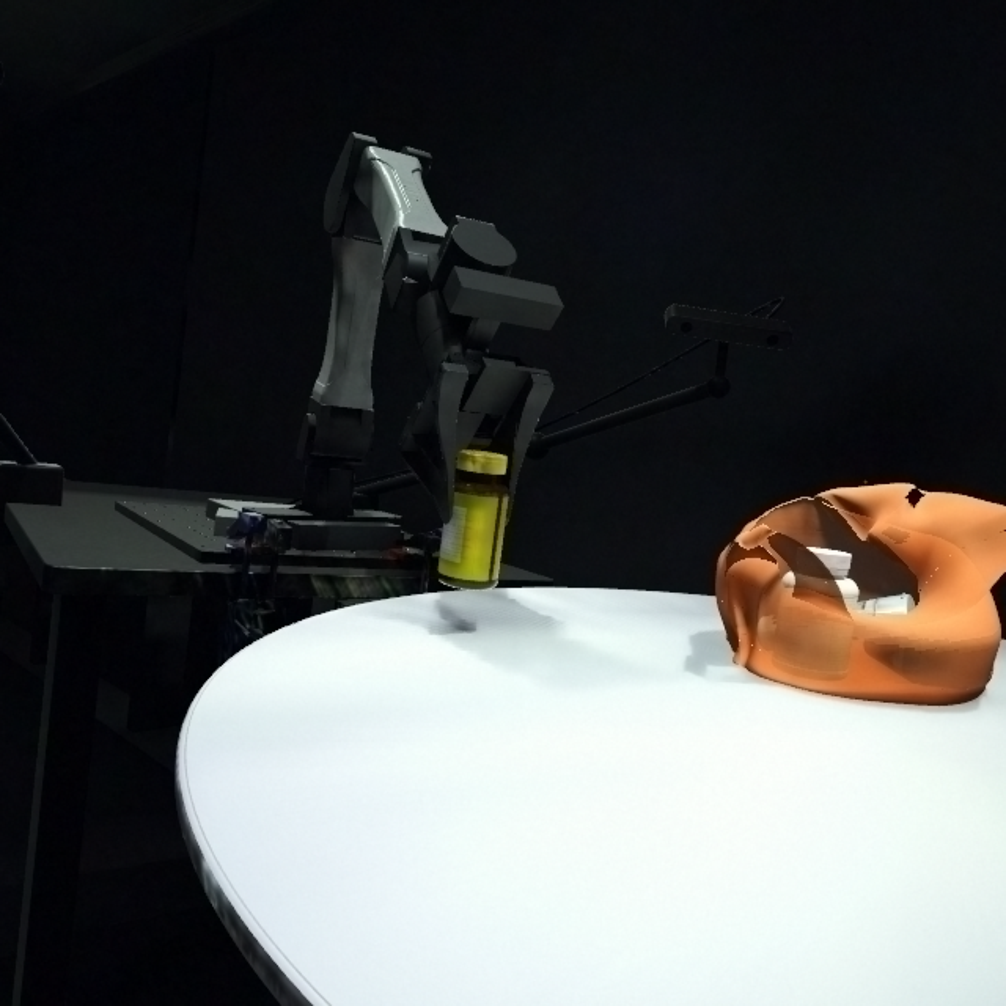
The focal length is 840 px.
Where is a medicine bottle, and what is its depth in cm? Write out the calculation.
Pixel: (486, 502)
Endpoints: (465, 589), (480, 473)
Span in pixels = sqrt((480 - 465)^2 + (589 - 473)^2) = 117 px
True span ≈ 9.2 cm
Distance = focal length * true span / span in pixels = 840 * 9.2 / 117 = 66.1 cm
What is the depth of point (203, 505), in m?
1.473
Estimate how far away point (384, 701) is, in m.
0.482
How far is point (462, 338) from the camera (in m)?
0.702
